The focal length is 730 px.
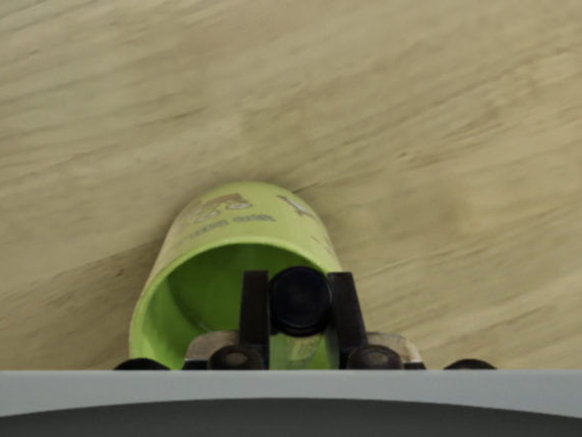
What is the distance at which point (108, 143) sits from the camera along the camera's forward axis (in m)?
0.343

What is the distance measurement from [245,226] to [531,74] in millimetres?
165

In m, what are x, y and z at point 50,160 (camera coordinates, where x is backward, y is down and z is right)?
(-0.344, -0.027, -0.114)

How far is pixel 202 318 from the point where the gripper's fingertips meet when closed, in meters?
0.165

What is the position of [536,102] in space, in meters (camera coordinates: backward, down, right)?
(-0.348, -0.054, 0.115)

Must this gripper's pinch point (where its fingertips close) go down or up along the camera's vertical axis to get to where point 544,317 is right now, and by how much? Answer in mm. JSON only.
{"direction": "down", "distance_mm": 27}

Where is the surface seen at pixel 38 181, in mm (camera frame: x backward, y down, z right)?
(-346, -18, -120)

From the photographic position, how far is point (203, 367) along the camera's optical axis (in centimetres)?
16.4

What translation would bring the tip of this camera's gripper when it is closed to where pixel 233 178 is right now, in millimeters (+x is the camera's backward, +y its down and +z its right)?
(-146, -42, -29)

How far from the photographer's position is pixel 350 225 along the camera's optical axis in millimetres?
359

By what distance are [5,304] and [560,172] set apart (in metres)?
0.279

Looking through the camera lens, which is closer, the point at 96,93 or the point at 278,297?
the point at 278,297

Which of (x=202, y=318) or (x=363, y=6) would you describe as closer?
(x=363, y=6)

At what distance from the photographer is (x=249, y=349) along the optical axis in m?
0.161

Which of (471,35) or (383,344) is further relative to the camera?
(471,35)

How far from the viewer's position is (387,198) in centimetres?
35.7

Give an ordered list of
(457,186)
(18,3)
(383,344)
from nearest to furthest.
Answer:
1. (383,344)
2. (18,3)
3. (457,186)

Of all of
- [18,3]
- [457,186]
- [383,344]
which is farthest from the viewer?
[457,186]

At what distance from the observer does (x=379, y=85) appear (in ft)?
1.124

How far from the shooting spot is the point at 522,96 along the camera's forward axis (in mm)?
347

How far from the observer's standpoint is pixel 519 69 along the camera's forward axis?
344mm

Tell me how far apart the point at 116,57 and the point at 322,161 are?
0.350 feet

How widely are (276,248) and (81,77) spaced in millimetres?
120

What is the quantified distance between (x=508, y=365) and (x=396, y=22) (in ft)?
0.603

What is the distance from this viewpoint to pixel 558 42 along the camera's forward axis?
1.121 ft

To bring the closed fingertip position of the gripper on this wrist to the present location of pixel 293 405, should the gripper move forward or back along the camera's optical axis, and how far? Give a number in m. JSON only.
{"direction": "back", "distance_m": 0.182}

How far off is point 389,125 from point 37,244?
17.9 cm
